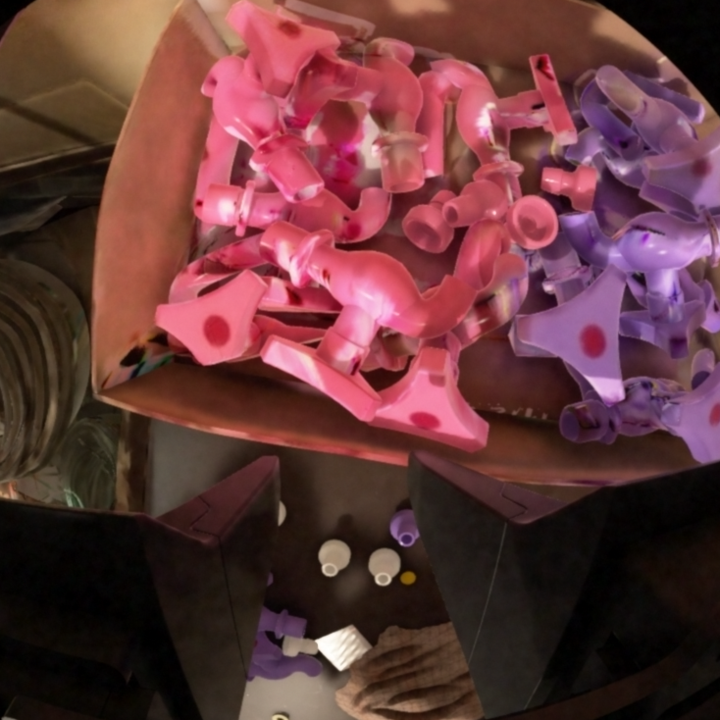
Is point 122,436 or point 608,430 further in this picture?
point 122,436

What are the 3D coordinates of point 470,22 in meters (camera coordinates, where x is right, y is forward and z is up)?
(0.063, 0.166, 0.175)

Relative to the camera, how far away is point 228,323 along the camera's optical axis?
15.7cm

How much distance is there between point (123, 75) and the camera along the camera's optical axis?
0.721 ft

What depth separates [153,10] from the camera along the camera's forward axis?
0.520ft

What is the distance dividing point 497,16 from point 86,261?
20.92 inches

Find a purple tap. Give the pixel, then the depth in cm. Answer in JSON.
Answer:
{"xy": [633, 418], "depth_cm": 16.3}

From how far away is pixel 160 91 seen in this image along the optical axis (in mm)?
160

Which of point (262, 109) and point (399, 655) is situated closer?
point (262, 109)

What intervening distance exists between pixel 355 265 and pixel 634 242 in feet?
0.414

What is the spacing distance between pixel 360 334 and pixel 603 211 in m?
0.160

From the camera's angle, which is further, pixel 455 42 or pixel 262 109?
pixel 455 42

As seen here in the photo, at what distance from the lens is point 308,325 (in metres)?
0.216

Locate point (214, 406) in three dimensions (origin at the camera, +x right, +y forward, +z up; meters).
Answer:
(-0.066, 0.182, -0.021)

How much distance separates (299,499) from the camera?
318 millimetres

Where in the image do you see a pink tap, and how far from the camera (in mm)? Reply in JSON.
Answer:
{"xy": [381, 296], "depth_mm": 155}

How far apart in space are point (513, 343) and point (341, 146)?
0.450 ft

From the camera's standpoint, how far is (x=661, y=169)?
0.135 m

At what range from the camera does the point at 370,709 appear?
30.7cm
